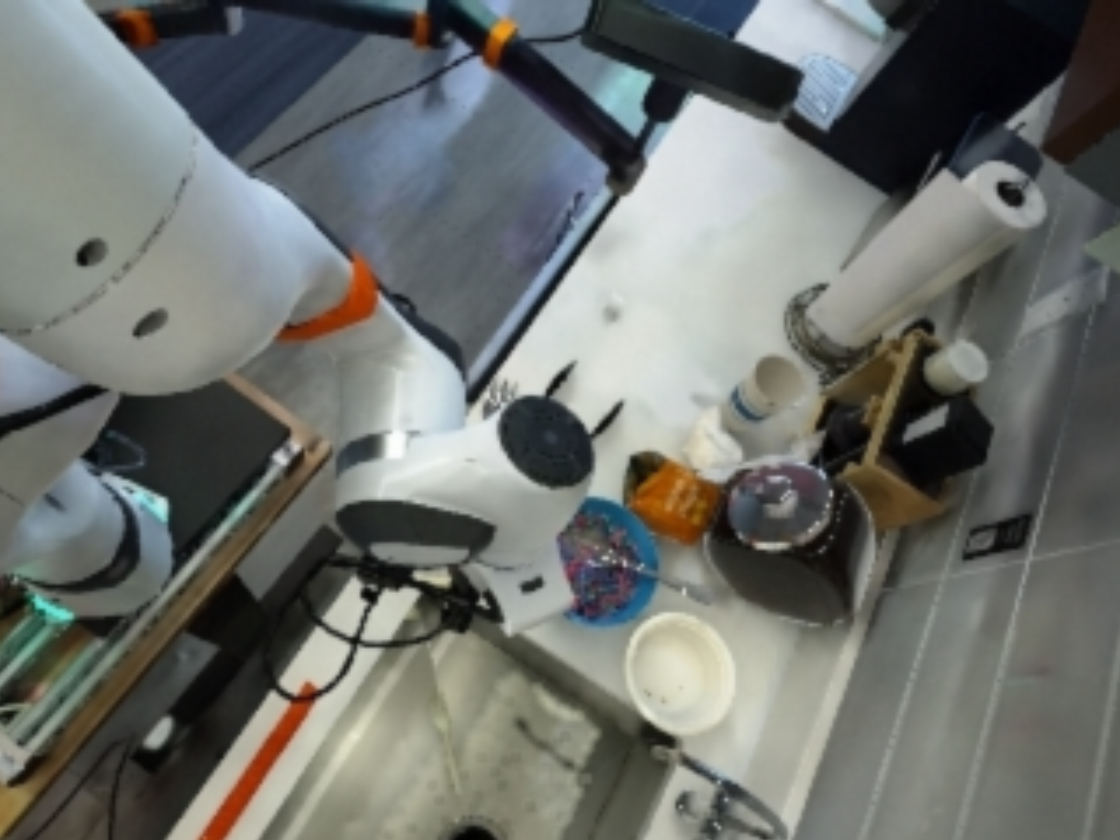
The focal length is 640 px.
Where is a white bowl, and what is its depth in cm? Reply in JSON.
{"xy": [677, 691], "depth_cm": 87.7}
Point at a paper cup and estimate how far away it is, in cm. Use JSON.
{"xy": [768, 386], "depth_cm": 99.5}
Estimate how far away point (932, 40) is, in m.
1.037
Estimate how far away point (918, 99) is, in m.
1.109
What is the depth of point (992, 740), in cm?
59.6
